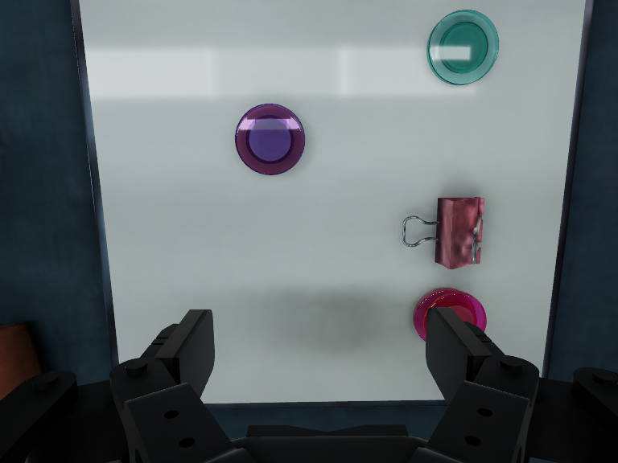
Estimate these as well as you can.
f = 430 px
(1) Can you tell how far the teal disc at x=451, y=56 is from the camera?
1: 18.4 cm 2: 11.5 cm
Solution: 1
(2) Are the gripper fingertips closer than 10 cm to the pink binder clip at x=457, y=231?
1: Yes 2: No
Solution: 1
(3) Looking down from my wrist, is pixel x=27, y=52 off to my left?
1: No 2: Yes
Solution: 2
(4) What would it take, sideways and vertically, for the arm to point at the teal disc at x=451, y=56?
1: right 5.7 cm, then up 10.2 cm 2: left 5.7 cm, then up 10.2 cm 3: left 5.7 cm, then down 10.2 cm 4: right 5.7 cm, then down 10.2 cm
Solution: 1
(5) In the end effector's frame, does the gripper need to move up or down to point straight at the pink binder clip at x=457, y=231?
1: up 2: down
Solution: 1
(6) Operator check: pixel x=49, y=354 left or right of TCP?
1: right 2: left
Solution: 2
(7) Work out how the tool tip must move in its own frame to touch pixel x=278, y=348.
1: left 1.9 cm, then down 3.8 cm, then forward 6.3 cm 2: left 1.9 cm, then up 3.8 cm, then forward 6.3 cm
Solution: 1
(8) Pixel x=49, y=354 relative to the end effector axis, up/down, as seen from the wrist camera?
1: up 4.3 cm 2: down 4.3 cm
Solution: 2
